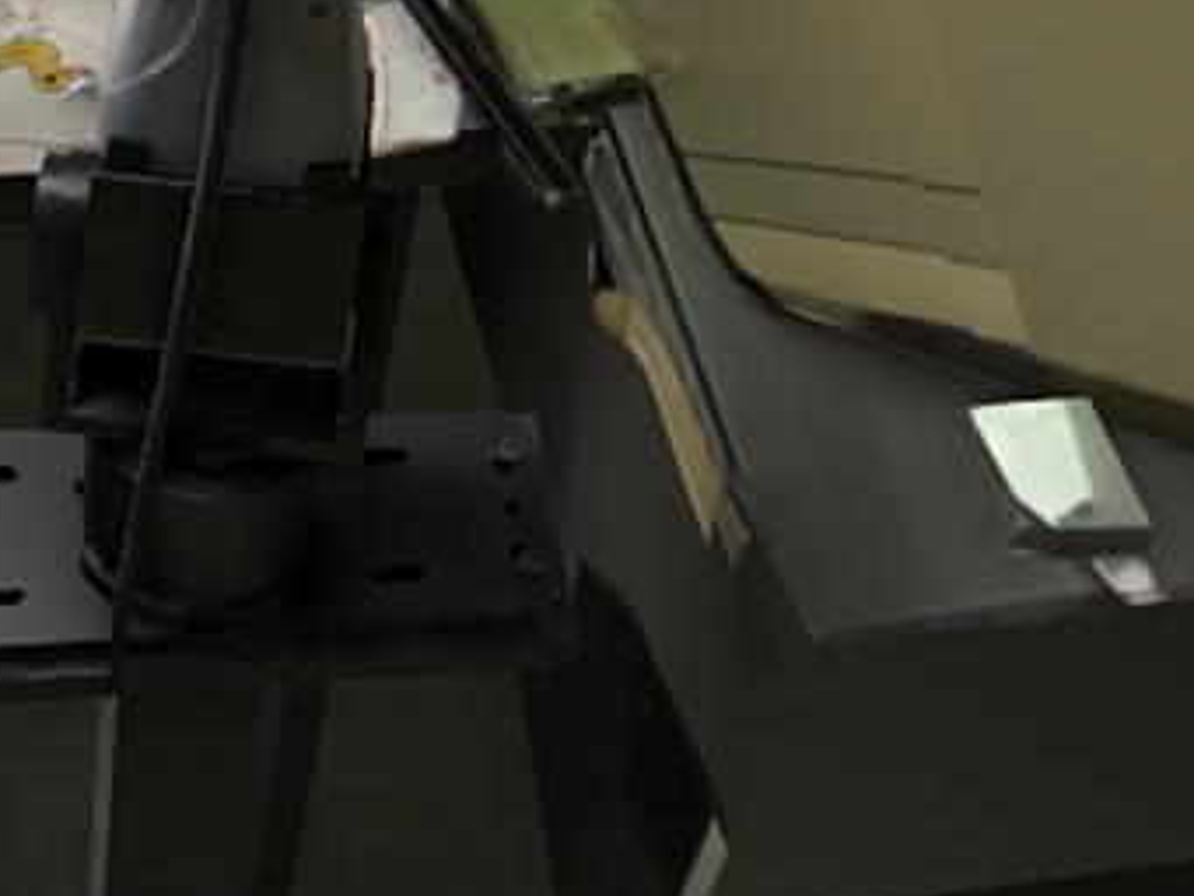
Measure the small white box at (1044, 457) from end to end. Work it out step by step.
Real span ~ 4.9 cm
Opposite edges: (1021, 402), (1083, 545)
Span in the image = sqrt((1083 - 1021)**2 + (545 - 402)**2) = 156 px
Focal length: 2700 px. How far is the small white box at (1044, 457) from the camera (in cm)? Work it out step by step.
Distance = focal length * real span / span in the image = 2700 * 4.9 / 156 = 84.8 cm
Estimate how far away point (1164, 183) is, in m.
0.892
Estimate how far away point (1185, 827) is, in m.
0.963
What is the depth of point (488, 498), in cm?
77.7
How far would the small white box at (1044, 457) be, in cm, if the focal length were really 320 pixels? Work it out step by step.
Distance = focal length * real span / span in the image = 320 * 4.9 / 156 = 10.1 cm
